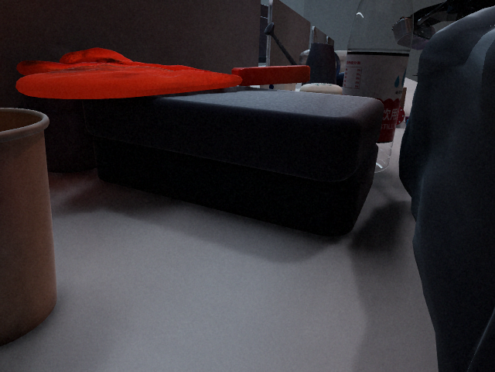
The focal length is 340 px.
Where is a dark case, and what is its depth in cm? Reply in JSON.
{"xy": [283, 132], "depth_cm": 22.3}
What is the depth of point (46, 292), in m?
0.160
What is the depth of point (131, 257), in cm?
21.5
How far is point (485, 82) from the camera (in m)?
0.098
